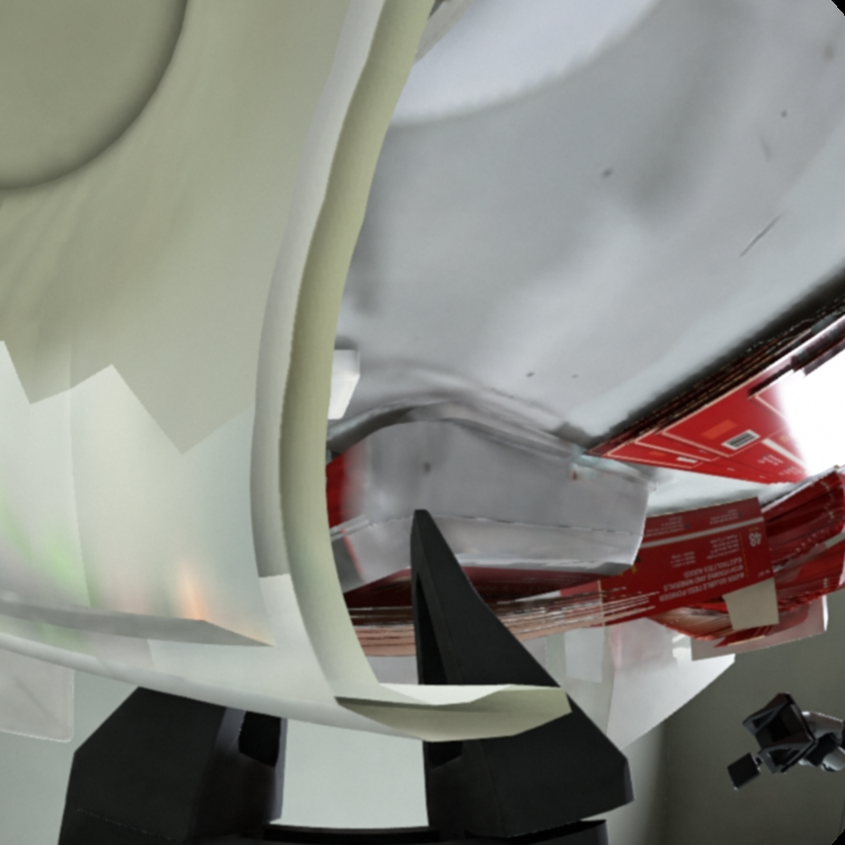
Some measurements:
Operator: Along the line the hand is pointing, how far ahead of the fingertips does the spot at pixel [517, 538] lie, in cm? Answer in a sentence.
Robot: In the gripper's forward direction, the gap from the tips to the spot at pixel [517, 538] measures 3.2 centimetres.
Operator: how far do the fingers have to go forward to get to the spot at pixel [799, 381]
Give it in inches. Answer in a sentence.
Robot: In the pointing direction, the distance still to close between the jaws and the spot at pixel [799, 381] is 0.7 inches.
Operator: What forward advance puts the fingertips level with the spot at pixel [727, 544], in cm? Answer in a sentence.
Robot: The fingertips would draw level with the spot at pixel [727, 544] after a forward move of 9.7 centimetres.
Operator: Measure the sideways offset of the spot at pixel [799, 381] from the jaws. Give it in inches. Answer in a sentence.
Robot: Seen from the wrist camera, the spot at pixel [799, 381] is offset from the fingertips by 6.2 inches to the right.
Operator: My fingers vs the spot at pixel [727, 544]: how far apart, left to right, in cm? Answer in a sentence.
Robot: Measured sideways from the fingers, the position of the spot at pixel [727, 544] is 37.2 centimetres to the right.
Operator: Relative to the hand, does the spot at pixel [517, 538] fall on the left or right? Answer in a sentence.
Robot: Measured against the claw, the spot at pixel [517, 538] lies right.
